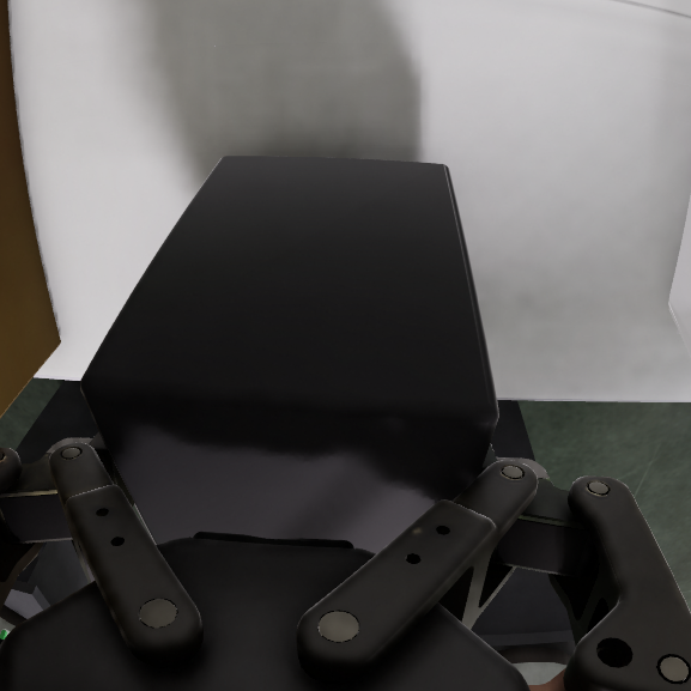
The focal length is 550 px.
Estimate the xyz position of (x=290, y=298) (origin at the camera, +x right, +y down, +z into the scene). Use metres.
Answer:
(-0.013, -0.011, 0.126)

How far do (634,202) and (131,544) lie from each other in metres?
0.24

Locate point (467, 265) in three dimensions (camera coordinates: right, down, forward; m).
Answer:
(0.032, -0.021, 0.139)

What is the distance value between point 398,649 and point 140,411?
6.8 centimetres

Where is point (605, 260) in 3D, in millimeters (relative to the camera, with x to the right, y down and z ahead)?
(125, -41, 241)

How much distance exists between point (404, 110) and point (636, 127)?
4.11 inches

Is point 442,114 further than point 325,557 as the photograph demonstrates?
Yes

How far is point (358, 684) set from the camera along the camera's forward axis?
0.07 meters

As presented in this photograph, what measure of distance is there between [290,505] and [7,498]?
0.07 meters

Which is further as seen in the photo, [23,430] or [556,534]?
[23,430]

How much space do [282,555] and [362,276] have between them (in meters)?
0.07

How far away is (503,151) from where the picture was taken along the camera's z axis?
0.715 feet

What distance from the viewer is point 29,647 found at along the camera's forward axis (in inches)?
2.57

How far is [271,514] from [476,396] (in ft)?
0.19

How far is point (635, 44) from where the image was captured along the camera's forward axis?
18.5 cm

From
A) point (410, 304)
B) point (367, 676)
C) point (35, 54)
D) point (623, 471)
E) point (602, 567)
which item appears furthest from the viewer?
point (623, 471)

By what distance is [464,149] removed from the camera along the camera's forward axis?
0.719 feet

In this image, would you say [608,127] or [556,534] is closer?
[556,534]

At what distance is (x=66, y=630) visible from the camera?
70 mm

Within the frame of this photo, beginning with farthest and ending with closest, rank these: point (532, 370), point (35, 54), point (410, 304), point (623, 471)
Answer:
point (623, 471)
point (532, 370)
point (35, 54)
point (410, 304)

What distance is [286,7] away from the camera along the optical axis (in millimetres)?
191

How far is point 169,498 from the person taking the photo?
0.13m

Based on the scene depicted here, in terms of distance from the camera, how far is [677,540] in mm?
1077
